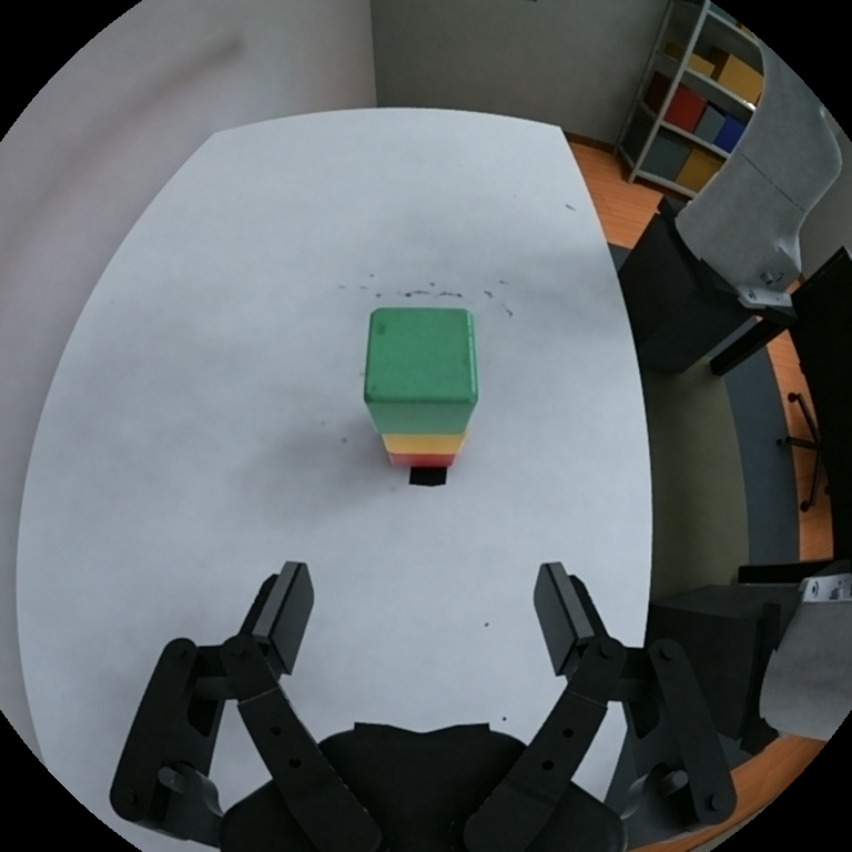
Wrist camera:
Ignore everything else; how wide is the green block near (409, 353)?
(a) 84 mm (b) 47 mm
(b)
